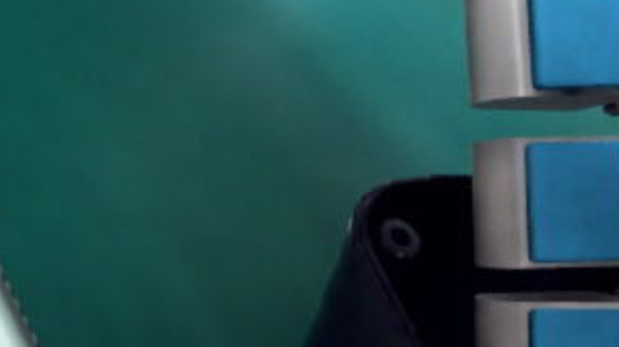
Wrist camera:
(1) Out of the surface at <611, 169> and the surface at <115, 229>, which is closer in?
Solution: the surface at <611, 169>
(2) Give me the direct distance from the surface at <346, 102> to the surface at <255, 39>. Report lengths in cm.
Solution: 5.2 cm
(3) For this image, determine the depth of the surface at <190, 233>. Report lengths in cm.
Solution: 20.7 cm
